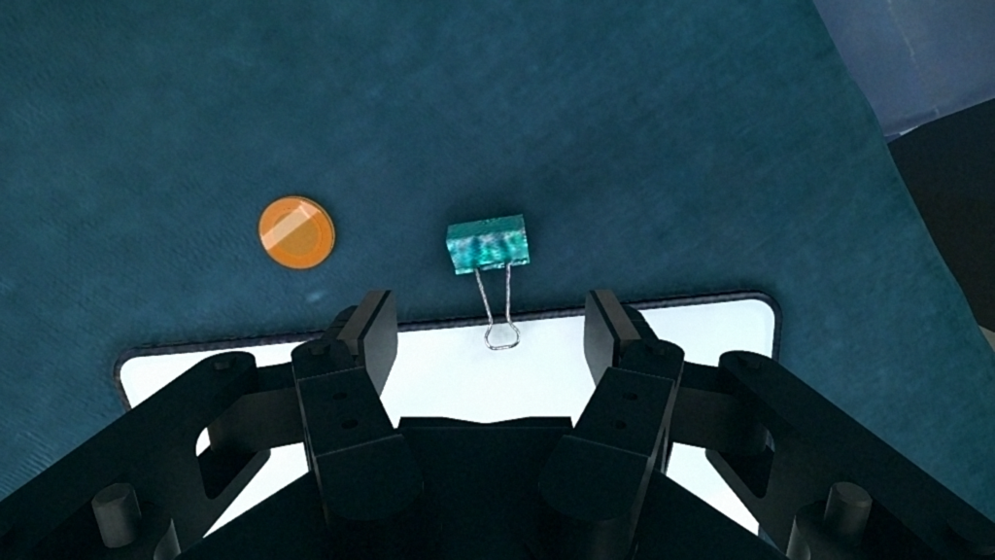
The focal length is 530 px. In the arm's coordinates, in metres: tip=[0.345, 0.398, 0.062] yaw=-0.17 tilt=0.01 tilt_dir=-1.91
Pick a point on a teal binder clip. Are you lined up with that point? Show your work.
Teal binder clip: at (470, 251)
Spot straight below the gripper: (492, 257)
Error right in the image ≈ -0.009 m
Error up in the image ≈ 0.004 m
Image right, in the arm's axes = (cos(yaw), sin(yaw)) = (cos(-0.17), sin(-0.17)) = (0.986, -0.169)
Image up, in the arm's axes = (-sin(yaw), cos(yaw)) = (0.169, 0.986)
Move = error right · image right + error up · image up = -0.009 · (0.986, -0.169) + 0.004 · (0.169, 0.986) = (-0.008, 0.005) m
Goal = tip + move = (0.345, 0.398) + (-0.008, 0.005) = (0.337, 0.403) m
Distance to move = √((-0.008)² + 0.005²) = 0.009 m
Lined up (within 0.02 m)? 0.009 < 0.02, so yes
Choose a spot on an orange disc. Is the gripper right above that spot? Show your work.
Orange disc: at (287, 233)
Spot straight below the gripper: (492, 257)
Error right in the image ≈ -0.085 m
Error up in the image ≈ 0.011 m
Image right, in the arm's axes = (cos(yaw), sin(yaw)) = (cos(-0.17), sin(-0.17)) = (0.986, -0.169)
Image up, in the arm's axes = (-sin(yaw), cos(yaw)) = (0.169, 0.986)
Move = error right · image right + error up · image up = -0.085 · (0.986, -0.169) + 0.011 · (0.169, 0.986) = (-0.082, 0.025) m
Goal = tip + move = (0.345, 0.398) + (-0.082, 0.025) = (0.263, 0.423) m
Distance to move = √((-0.082)² + 0.025²) = 0.086 m
Lined up (within 0.02 m)? 0.086 ≥ 0.02, so no
